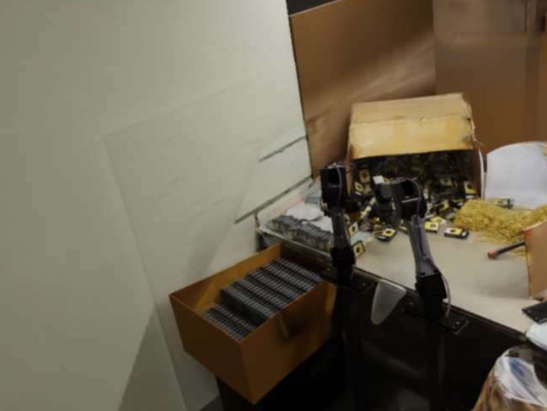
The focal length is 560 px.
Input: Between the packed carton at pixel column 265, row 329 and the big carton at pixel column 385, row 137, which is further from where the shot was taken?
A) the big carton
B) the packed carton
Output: A) the big carton
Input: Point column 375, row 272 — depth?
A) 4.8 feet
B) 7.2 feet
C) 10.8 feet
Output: B) 7.2 feet
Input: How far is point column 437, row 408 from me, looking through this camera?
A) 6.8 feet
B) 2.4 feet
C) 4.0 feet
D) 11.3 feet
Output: A) 6.8 feet
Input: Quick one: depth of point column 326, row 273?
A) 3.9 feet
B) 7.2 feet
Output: B) 7.2 feet
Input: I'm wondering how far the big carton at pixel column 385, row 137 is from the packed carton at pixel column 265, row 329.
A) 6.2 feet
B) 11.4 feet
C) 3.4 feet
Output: C) 3.4 feet
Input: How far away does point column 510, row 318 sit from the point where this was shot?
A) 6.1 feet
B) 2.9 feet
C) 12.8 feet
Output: A) 6.1 feet
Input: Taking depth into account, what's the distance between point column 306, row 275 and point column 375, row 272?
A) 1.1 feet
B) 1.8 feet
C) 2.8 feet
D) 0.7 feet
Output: A) 1.1 feet
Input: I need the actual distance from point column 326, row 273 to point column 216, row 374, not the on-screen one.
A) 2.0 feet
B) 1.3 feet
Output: A) 2.0 feet
